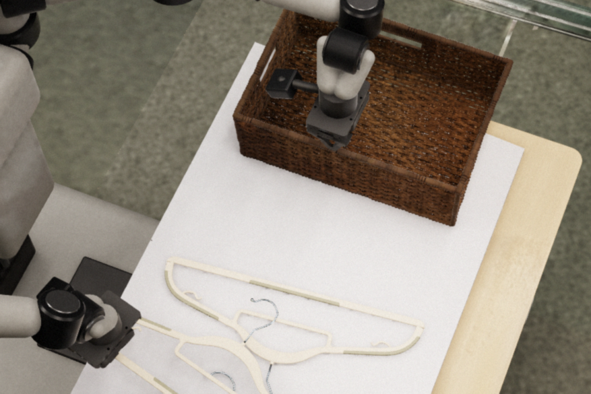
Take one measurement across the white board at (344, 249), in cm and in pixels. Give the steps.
Physical span ≈ 50.6 cm
Edge pixels: (180, 184), (468, 298)
Span in pixels = √((468 − 180)² + (298 − 184)²) = 310 px
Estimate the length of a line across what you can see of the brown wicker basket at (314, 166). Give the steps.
Physical span ≈ 29.1 cm
Edge pixels: (338, 188), (396, 21)
Span in pixels = √((396 − 338)² + (188 − 21)²) = 177 px
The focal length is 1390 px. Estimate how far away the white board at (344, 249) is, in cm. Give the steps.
Depth = focal length × physical span ÷ span in pixels = 1390 × 50.6 ÷ 310 = 226.9 cm
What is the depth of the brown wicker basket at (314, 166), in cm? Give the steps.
Depth = focal length × physical span ÷ span in pixels = 1390 × 29.1 ÷ 177 = 228.5 cm
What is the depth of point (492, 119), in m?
3.08
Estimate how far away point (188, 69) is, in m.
3.14
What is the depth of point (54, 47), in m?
3.17
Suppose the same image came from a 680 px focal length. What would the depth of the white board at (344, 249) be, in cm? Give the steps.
Depth = focal length × physical span ÷ span in pixels = 680 × 50.6 ÷ 310 = 111.0 cm
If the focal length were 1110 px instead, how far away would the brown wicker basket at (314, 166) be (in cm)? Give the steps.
Depth = focal length × physical span ÷ span in pixels = 1110 × 29.1 ÷ 177 = 182.5 cm
